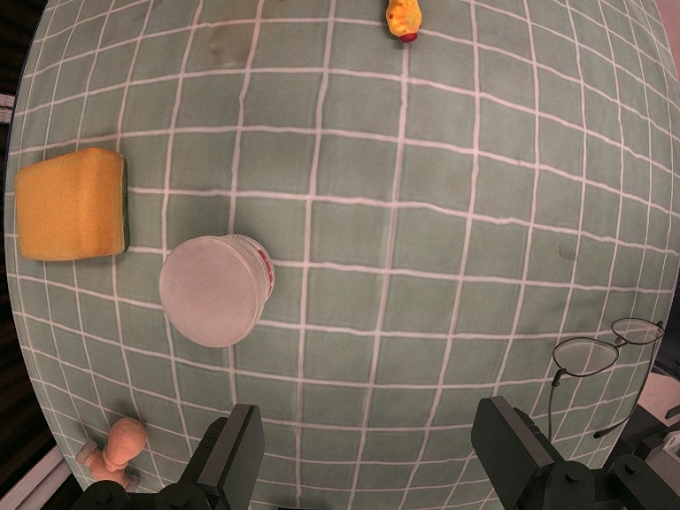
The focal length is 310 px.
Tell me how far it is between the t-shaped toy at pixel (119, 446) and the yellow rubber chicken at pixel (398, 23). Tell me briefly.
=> Just about 36.5 centimeters.
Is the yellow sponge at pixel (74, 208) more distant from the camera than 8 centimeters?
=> Yes.
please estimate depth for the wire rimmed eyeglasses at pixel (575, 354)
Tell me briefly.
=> 16.4 centimeters.
